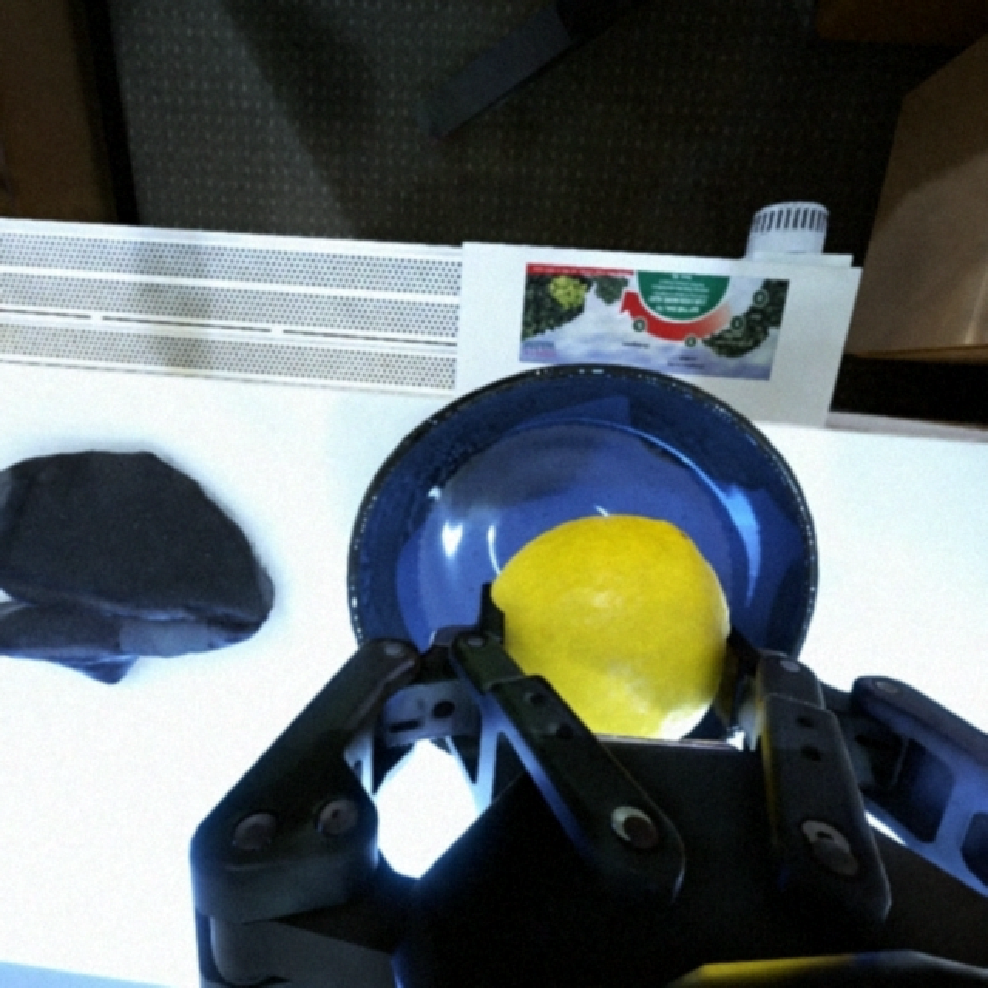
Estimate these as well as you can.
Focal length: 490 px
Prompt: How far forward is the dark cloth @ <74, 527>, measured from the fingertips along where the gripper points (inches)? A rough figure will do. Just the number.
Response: 3

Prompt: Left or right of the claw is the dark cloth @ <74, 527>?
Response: left

